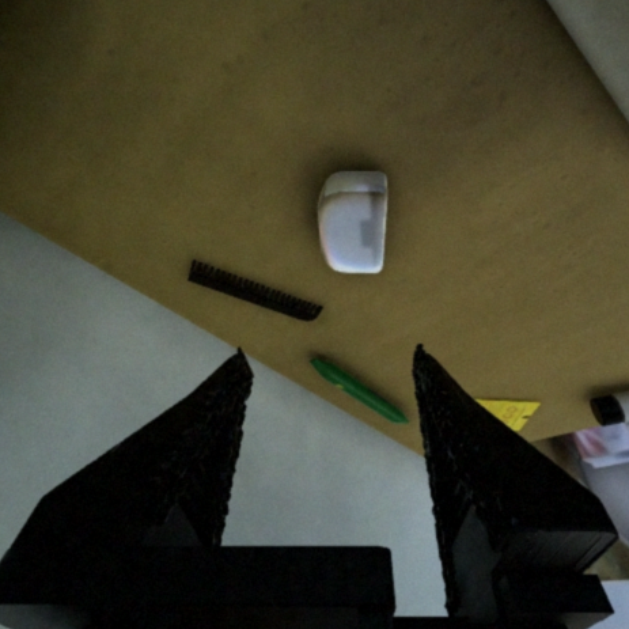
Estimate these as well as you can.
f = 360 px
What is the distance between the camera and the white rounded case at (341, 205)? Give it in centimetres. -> Close to 18.6 centimeters.
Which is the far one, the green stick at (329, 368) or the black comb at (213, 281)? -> the green stick
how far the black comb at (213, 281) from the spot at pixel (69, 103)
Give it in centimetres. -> About 12.8 centimeters apart.
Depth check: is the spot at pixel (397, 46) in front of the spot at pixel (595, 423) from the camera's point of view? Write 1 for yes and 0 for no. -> 1
